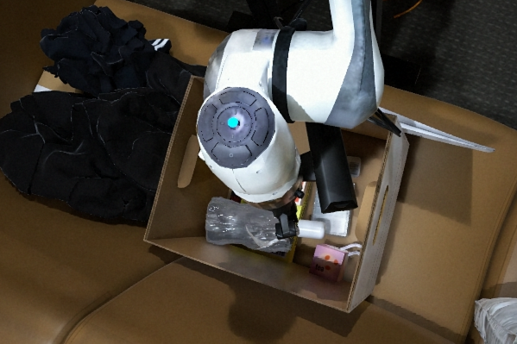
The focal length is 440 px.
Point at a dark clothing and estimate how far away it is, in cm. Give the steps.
Position in the image: (85, 42)
Endpoints: (84, 91), (117, 16)
Span in the image = sqrt((117 - 84)^2 + (91 - 16)^2) = 82 px
Real span: about 17.4 cm
Distance = focal length * real span / span in the image = 440 * 17.4 / 82 = 93.4 cm
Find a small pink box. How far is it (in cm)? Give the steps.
Position in the image: (330, 263)
Endpoints: (313, 257), (345, 267)
Span in the image = sqrt((345 - 313)^2 + (267 - 257)^2) = 34 px
Real span: about 7.2 cm
Distance = focal length * real span / span in the image = 440 * 7.2 / 34 = 93.2 cm
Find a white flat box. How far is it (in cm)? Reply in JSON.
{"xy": [438, 134], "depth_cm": 76.3}
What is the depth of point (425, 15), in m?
1.567
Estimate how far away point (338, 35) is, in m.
0.405
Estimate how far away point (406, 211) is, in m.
0.942
